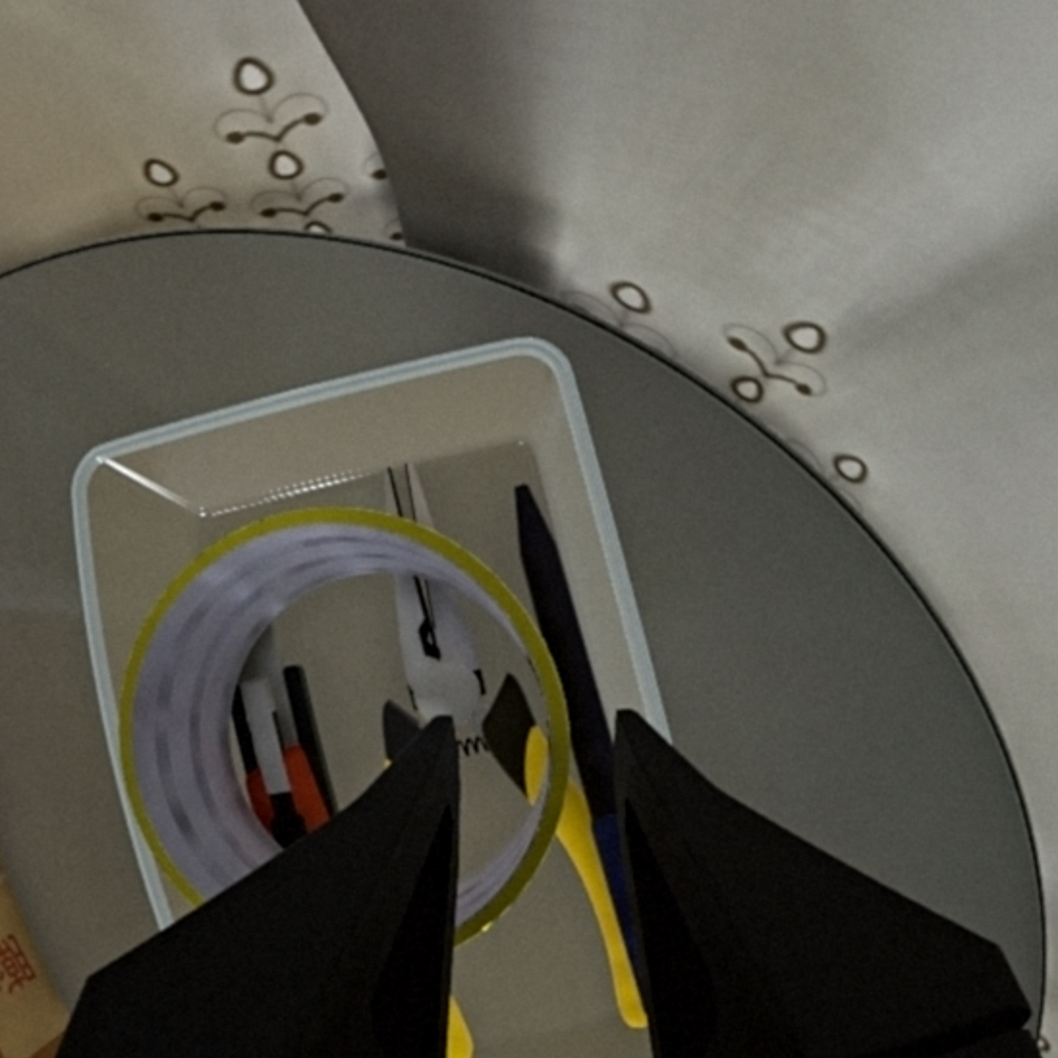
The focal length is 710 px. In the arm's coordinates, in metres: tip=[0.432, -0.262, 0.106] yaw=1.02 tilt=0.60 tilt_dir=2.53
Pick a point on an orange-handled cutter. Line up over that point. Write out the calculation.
Orange-handled cutter: pixel (304, 796)
Spot straight below the gripper: (527, 713)
Offset right in the picture: about -0.054 m
Offset up in the picture: about -0.020 m
Picture right, in the arm's axes = (cos(yaw), sin(yaw)) = (cos(1.02), sin(1.02)) = (0.523, 0.852)
Picture up, in the arm's axes = (-sin(yaw), cos(yaw)) = (-0.852, 0.523)
Move = offset right * picture right + offset up * picture up = -0.054 * (0.523, 0.852) + (-0.020) * (-0.852, 0.523) = (-0.011, -0.056) m
New position = tip + move = (0.432, -0.262) + (-0.011, -0.056) = (0.421, -0.318) m
Distance to move = sqrt((-0.011)^2 + (-0.056)^2) = 0.057 m
Lined up before moving (within 0.02 m)? 0.057 >= 0.02, so no
